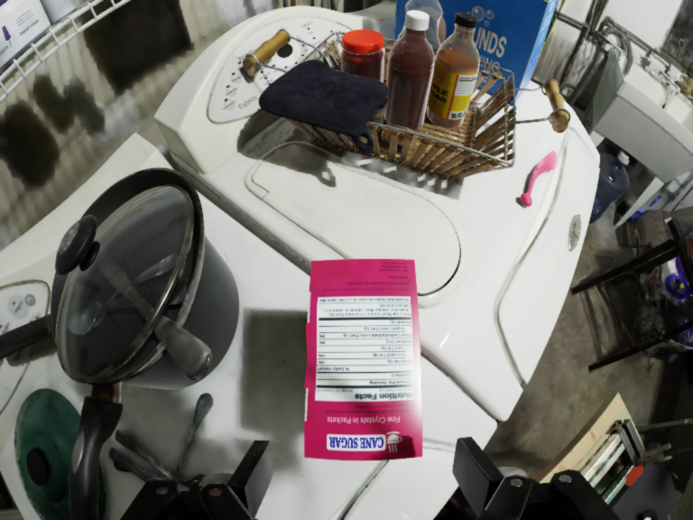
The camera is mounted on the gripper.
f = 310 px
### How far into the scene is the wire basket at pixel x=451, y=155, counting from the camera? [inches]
Roughly 16.8 inches from the viewpoint.

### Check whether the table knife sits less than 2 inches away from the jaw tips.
no

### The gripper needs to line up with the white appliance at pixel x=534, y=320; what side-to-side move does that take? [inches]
From here, 10.1 inches to the right.

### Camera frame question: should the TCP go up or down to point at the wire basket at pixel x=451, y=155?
Up, toward the wire basket at pixel x=451, y=155.

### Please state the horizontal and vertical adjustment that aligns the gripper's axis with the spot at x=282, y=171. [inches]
The alignment correction needed for the spot at x=282, y=171 in gripper coordinates is 3.8 inches to the left and 8.7 inches up.

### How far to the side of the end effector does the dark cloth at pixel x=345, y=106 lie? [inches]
My estimate is 0.4 inches to the left.

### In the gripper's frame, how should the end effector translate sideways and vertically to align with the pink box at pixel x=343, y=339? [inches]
You'd move 0.4 inches to the left and 1.8 inches up.

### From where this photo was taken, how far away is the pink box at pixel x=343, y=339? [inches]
Maybe 6.8 inches.

